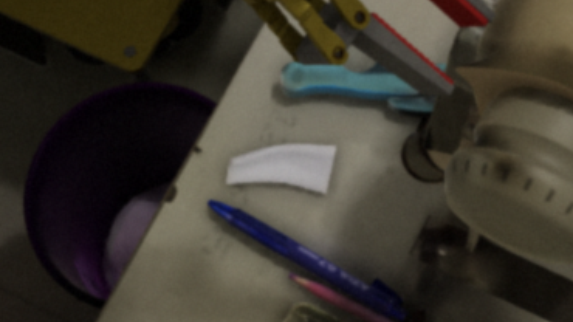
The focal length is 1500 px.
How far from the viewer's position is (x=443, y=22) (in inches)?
37.23

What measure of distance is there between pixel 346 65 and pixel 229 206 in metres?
0.12

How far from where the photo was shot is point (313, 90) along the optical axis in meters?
0.93

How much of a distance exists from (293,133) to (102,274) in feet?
2.76

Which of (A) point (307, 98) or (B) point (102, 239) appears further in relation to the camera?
(B) point (102, 239)

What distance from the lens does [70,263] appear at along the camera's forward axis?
1604mm

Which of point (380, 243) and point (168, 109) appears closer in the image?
point (380, 243)

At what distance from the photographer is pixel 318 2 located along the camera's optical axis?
0.69 meters

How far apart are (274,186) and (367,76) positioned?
0.09 m

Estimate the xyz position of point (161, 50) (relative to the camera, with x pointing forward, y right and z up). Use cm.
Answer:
(181.1, -15.1, 13.4)

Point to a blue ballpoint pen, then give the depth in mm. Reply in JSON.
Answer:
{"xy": [290, 250], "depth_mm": 893}

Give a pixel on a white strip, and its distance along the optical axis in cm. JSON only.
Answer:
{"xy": [316, 164], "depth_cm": 91.7}

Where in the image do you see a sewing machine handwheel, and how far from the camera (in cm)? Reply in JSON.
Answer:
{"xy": [556, 183], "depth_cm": 68.9}

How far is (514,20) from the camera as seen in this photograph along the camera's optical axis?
712mm

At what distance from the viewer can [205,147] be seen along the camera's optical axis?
932 millimetres

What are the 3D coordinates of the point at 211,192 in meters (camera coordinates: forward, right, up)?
(0.922, -0.046, -0.019)

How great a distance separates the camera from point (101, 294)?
5.531ft

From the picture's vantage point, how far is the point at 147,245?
914mm

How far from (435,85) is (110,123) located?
0.91 m

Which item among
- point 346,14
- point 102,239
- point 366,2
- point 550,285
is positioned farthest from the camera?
point 102,239
